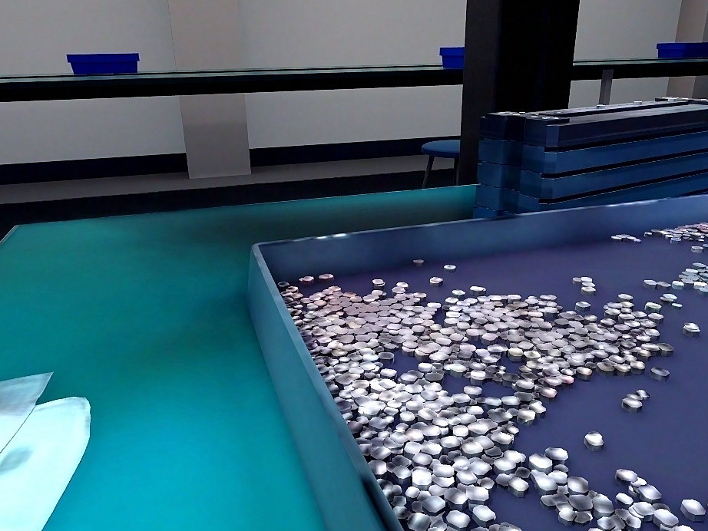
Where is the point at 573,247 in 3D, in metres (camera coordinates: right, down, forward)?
(0.106, -0.009, 0.280)

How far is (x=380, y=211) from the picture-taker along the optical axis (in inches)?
14.95

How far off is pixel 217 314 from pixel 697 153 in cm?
30.1

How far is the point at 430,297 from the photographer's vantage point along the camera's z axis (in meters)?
0.227

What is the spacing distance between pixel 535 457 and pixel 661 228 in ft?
0.704

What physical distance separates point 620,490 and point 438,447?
0.041 m

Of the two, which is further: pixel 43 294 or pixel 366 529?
pixel 43 294

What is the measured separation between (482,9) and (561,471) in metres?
0.687

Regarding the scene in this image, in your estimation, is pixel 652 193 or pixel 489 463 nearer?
pixel 489 463

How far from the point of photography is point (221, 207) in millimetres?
397

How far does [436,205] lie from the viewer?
0.392 meters

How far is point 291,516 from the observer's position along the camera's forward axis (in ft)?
0.434

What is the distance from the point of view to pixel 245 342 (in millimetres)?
212

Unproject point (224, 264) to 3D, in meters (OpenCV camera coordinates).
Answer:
(-0.065, -0.001, 0.291)

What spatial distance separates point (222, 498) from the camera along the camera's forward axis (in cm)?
13.8

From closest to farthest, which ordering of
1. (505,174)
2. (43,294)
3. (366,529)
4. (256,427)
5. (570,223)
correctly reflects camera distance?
1. (366,529)
2. (256,427)
3. (43,294)
4. (570,223)
5. (505,174)

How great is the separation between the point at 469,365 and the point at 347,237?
0.310ft

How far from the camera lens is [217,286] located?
0.263m

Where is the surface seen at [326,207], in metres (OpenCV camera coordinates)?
(-0.018, -0.039, 0.392)

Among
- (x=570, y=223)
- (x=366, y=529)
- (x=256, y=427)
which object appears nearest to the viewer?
(x=366, y=529)

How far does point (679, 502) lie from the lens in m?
0.123

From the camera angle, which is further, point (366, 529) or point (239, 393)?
point (239, 393)

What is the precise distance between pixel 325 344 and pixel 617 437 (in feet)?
0.292
